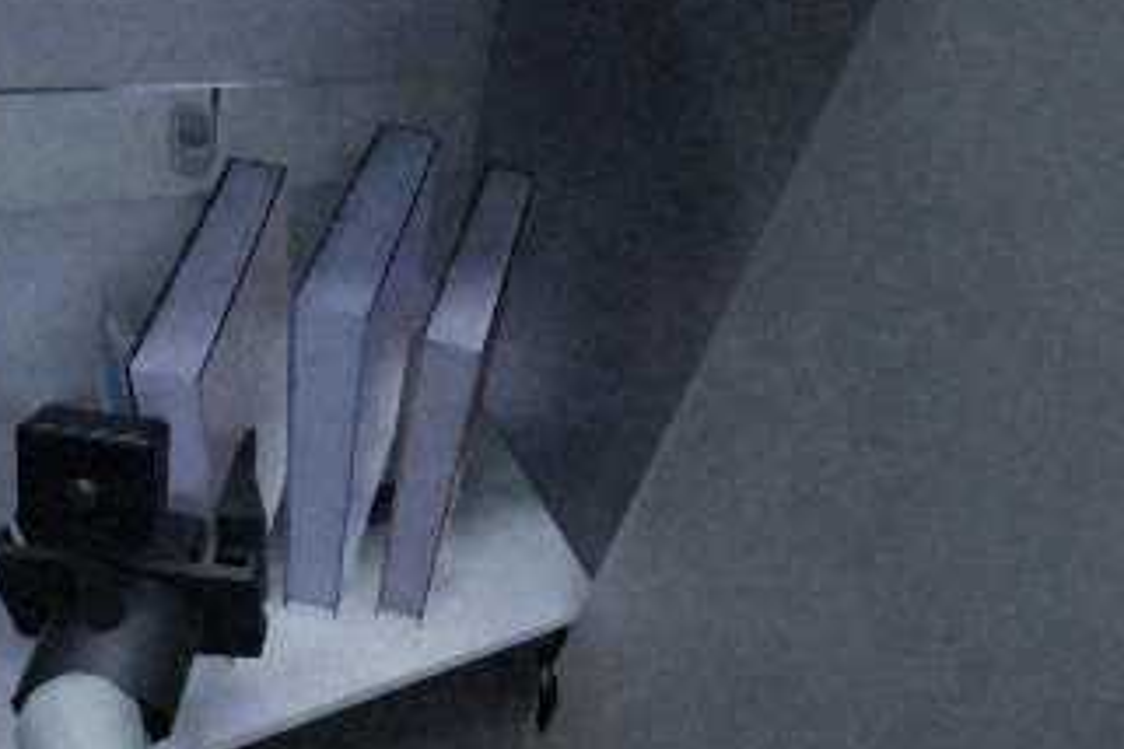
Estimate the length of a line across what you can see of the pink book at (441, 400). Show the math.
Actual size ~ 27.8 cm
Opposite edges: (389, 612), (501, 164)
Size in pixels = sqrt((501 - 389)**2 + (612 - 164)**2) = 462 px
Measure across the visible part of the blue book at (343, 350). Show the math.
Actual size ~ 28.4 cm
Opposite edges: (303, 604), (380, 126)
Size in pixels = sqrt((380 - 303)**2 + (604 - 126)**2) = 484 px
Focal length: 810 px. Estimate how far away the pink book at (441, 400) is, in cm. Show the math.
Distance = focal length * actual size / size in pixels = 810 * 27.8 / 462 = 48.7 cm
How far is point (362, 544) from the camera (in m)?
0.554
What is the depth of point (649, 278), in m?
0.439
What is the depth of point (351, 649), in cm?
50.1
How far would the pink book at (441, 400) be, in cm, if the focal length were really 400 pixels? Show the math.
Distance = focal length * actual size / size in pixels = 400 * 27.8 / 462 = 24.1 cm
